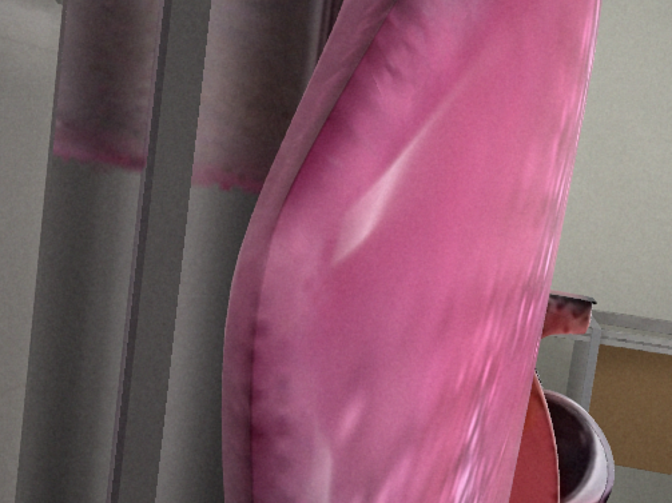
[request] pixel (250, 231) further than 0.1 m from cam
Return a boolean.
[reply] false
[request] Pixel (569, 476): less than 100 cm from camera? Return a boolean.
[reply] true
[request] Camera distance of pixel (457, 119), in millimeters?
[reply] Approximately 82 mm.
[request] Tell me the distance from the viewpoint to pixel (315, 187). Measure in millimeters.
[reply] Maybe 63 mm.
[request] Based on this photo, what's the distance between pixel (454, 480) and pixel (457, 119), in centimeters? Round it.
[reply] That's roughly 5 cm.
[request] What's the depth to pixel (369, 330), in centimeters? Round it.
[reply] 7 cm.
